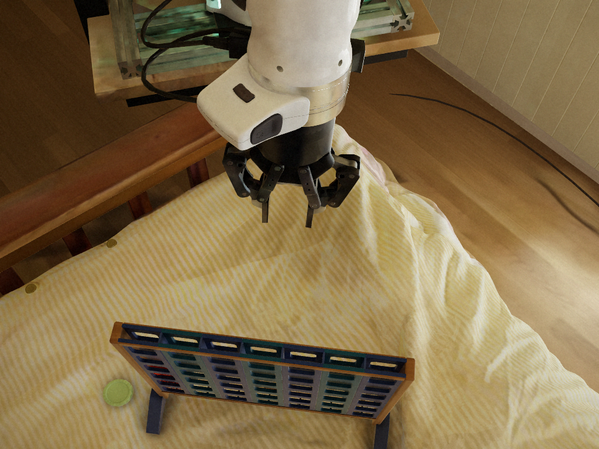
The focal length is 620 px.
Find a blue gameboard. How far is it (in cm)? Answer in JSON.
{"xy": [350, 379], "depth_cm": 54.2}
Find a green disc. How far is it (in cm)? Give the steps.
Location: (124, 390)
Edge pixels: (107, 403), (128, 382)
Span in the image = √((128 - 107)² + (403 - 382)²) = 30 px
Actual span ≈ 3.3 cm
Depth = focal length × actual span / span in the image = 620 × 3.3 / 30 = 68.2 cm
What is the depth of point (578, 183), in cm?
192.2
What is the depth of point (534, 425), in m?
0.69
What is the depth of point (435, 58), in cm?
217.5
